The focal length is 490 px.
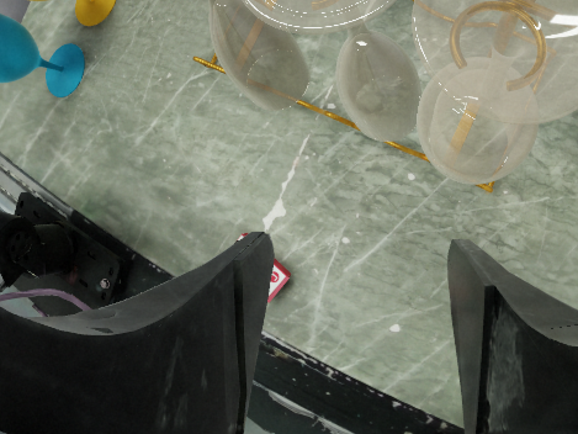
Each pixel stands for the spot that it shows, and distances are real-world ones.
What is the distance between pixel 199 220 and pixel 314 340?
0.188m

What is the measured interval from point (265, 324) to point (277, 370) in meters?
0.054

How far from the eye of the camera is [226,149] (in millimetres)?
544

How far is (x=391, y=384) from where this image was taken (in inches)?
19.82

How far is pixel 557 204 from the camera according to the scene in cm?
44.2

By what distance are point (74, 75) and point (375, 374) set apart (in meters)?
0.533

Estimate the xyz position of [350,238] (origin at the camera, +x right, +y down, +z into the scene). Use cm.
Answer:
(6.4, 2.3, 50.8)

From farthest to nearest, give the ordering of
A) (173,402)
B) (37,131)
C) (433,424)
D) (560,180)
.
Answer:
(37,131), (433,424), (560,180), (173,402)

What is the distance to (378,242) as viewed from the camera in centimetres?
49.9

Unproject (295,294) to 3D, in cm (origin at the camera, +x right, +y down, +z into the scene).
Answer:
(0.6, 8.4, 52.9)

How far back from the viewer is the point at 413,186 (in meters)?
0.486

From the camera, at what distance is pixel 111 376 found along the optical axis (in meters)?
0.066

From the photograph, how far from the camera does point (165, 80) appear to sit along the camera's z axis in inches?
22.21

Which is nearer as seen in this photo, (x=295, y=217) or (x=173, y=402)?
(x=173, y=402)

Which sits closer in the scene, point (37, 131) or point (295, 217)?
point (295, 217)

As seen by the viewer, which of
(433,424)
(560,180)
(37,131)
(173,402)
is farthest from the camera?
(37,131)

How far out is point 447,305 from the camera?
48.2 centimetres

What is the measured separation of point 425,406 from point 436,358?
5.9cm

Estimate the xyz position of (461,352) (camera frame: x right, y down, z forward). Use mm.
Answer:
(46, 37, 123)

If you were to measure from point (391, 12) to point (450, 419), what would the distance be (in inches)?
17.69

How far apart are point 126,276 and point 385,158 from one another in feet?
1.138

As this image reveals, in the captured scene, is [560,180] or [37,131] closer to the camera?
[560,180]

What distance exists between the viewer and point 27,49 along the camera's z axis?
0.497 metres
